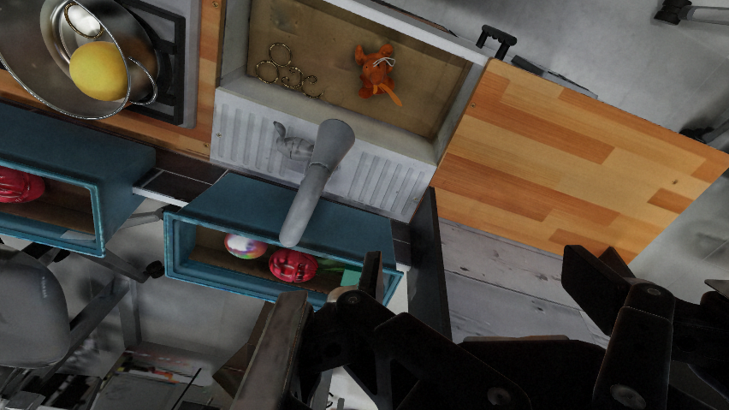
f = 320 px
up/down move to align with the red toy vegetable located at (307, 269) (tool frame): 0.122 m down
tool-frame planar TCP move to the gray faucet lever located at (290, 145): 0.179 m left, 0.018 m up
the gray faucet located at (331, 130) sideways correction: 0.099 m left
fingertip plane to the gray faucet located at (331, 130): 0.151 m
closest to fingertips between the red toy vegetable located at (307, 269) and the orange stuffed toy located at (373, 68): The red toy vegetable
